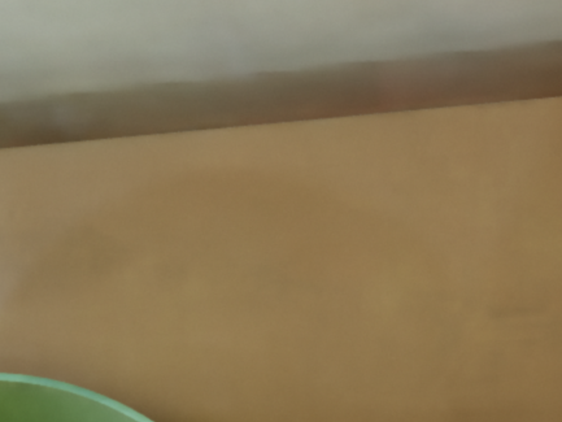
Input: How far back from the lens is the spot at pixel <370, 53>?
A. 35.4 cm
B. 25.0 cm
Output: B.
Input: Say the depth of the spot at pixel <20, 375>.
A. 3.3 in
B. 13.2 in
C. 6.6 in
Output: C.
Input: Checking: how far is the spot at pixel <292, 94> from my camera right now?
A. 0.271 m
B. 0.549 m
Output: A.
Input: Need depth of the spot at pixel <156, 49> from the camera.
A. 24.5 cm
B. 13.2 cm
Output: A.
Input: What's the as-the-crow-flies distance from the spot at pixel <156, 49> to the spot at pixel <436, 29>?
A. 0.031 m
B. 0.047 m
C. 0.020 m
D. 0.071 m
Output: D.
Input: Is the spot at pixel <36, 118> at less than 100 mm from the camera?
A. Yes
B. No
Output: B.
